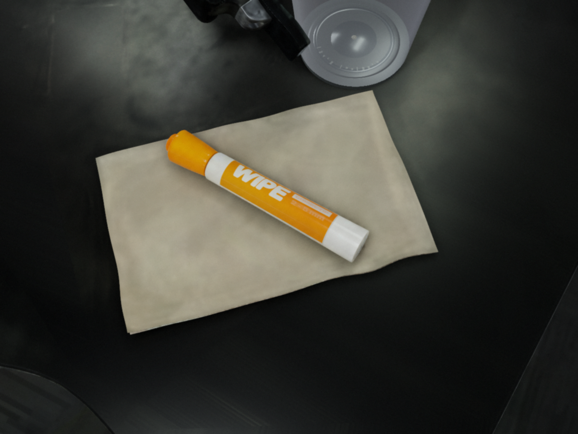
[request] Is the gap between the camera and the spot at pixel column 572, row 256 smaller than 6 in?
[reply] nope
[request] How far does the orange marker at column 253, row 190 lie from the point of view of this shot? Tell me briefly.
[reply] Around 12.1 in.
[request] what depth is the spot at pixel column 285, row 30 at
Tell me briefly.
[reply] Depth: 12.4 in.
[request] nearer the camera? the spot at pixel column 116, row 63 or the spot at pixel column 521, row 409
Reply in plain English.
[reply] The spot at pixel column 116, row 63, by the look of it.
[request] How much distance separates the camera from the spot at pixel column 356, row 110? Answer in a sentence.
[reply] The camera is 13.5 in from the spot at pixel column 356, row 110.
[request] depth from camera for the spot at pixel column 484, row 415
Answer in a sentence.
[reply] That's 10.9 in.
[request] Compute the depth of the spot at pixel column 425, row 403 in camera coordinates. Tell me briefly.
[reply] Close to 11.0 in.
